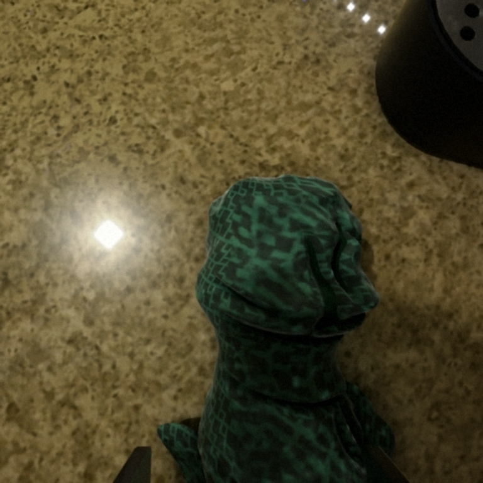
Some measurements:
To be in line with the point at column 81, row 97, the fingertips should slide 3.8 in left.
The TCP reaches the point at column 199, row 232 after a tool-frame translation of 1.1 in left, 4.0 in up and 0.7 in forward.
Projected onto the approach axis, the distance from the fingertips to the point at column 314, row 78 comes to 0.7 in.
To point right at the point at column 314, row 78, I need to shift 1.4 in right and 7.4 in up.
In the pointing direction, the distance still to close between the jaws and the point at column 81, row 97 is 0.8 in.
